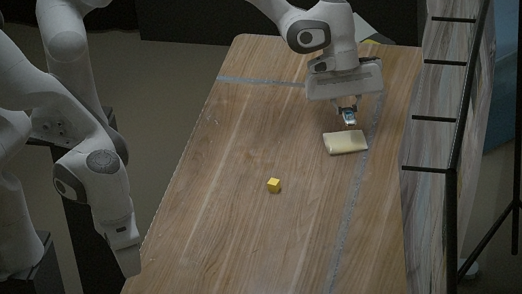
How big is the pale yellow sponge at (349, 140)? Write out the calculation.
Actual size ~ 10.6 cm
Edges: (324, 144), (365, 139)
Size in pixels = sqrt((365 - 324)**2 + (144 - 139)**2) = 41 px
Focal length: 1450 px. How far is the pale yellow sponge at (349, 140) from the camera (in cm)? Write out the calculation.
Depth = focal length * actual size / size in pixels = 1450 * 10.6 / 41 = 374.9 cm
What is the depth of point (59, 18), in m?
3.600
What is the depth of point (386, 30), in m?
5.423
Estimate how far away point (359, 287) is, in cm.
333.8
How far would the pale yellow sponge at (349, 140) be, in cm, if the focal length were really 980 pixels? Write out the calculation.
Depth = focal length * actual size / size in pixels = 980 * 10.6 / 41 = 253.4 cm
